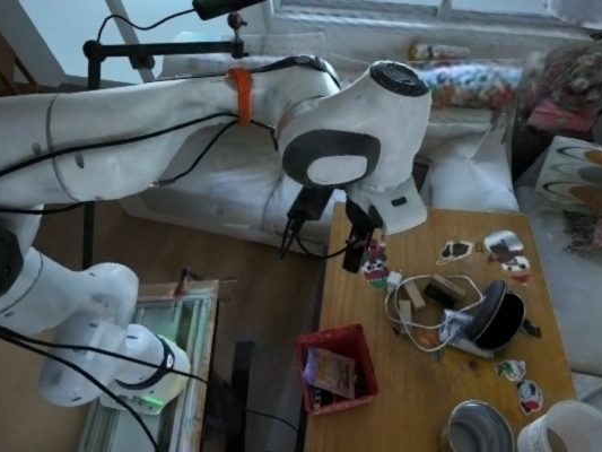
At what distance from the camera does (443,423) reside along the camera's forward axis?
65.6cm

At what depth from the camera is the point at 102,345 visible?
0.633 metres

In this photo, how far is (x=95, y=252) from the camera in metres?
2.103

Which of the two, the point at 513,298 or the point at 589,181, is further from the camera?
the point at 589,181

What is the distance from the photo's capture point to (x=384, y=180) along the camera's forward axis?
0.453 metres

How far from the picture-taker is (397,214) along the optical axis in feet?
1.511

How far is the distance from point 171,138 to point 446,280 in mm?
647

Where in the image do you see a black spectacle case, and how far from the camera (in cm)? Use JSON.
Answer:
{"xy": [499, 329], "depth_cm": 72.9}

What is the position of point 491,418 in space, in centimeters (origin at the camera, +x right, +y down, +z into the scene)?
(30.9, 31.1, 57.0)

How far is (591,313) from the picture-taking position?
1.308 m

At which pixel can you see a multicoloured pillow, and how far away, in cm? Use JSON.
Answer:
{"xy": [448, 87], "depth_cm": 165.1}

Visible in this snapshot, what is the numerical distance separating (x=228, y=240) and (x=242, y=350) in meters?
0.678

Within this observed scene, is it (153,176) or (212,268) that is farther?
(212,268)

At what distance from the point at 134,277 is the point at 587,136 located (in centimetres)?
206.1

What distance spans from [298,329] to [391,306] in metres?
1.021

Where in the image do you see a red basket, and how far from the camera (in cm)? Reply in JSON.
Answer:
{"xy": [345, 342], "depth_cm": 74.3}

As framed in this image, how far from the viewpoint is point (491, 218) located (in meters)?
0.915

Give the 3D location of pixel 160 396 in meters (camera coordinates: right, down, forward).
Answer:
(-0.332, 0.405, 0.879)

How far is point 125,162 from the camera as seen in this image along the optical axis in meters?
0.360

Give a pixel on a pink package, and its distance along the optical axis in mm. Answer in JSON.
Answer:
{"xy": [544, 113], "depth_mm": 1706}

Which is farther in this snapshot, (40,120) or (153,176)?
(153,176)
